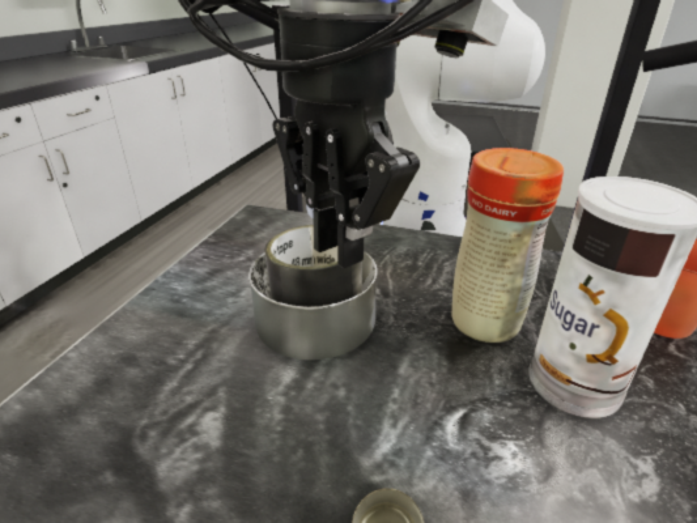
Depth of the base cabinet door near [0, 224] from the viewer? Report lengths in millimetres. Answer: 1830 millimeters.
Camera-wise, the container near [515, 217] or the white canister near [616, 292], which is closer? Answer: The white canister.
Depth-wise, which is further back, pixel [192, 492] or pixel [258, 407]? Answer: Pixel [258, 407].
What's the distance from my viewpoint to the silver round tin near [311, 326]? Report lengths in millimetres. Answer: 394 millimeters.
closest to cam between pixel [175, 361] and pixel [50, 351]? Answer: Pixel [175, 361].
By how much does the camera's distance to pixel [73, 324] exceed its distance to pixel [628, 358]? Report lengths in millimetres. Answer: 1644 millimeters.
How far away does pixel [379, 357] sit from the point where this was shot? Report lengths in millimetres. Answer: 420 millimeters.
